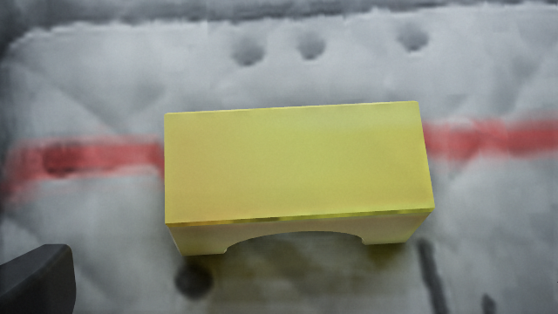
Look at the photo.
(1) For this image, determine the depth of the yellow block at (384,199). Use inches. No need to be exact. Don't use digits.
Solution: Six inches
(2) Camera-to-point (143,229) range? Use inches. No need to be exact. Don't use digits.
Solution: Seven inches
(3) What's the distance to point (261,84) from the camera position? Use inches. No need to be exact. Don't use digits.
Solution: Seven inches
(4) please estimate depth for point (526,237)
Use inches. No need to be exact. Don't use digits.
Solution: Seven inches
(5) Can you estimate how far point (143,229) is from point (462,208)? Use inches. No need to be exact. Don't use digits.
Solution: Three inches
(6) Determine whether point (330,219) is located at a distance greater than 2 inches from the camera.
Solution: Yes
(7) Depth estimate for point (347,284), please. Use inches. No need to be exact. Don't use digits.
Solution: Seven inches
(8) Looking at this photo, what's the depth of point (462,208)? Use inches. No need to be exact. Don't use digits.
Solution: Seven inches
